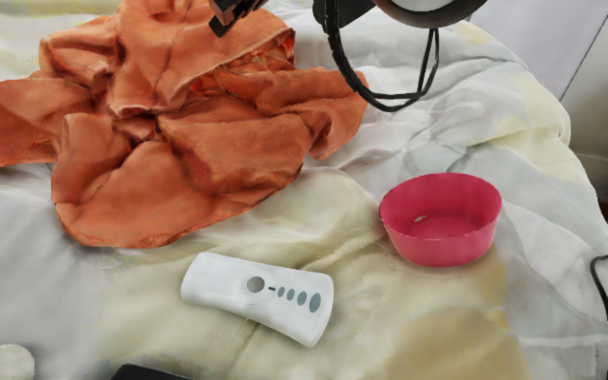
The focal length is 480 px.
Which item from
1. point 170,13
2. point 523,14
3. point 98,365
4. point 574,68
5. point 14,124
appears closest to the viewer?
point 98,365

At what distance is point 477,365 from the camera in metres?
0.387

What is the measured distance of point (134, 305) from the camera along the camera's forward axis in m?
0.424

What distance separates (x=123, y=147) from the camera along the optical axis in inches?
20.66

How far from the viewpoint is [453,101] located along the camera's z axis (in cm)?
67.0

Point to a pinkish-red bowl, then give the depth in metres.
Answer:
[455, 201], 0.528 metres

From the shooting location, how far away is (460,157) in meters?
0.609

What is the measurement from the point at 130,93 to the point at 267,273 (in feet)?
0.969

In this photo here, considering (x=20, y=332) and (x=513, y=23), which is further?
(x=513, y=23)

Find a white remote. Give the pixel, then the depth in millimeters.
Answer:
(290,291), 399 millimeters

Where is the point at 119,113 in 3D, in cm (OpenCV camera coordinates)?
(-20.6, -8.5, 53.2)

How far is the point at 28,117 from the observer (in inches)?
21.23

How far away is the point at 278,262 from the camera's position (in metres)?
0.440

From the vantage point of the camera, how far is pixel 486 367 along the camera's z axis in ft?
1.268

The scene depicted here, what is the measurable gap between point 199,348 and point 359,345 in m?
0.133

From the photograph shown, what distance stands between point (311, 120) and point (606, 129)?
1423mm

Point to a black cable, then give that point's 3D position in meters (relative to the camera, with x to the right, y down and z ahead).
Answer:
(598,283), at (0.272, 0.086, 0.440)

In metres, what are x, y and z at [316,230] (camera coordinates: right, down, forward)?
(0.014, 0.043, 0.505)

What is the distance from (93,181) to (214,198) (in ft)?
0.432

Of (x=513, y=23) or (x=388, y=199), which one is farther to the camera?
(x=513, y=23)
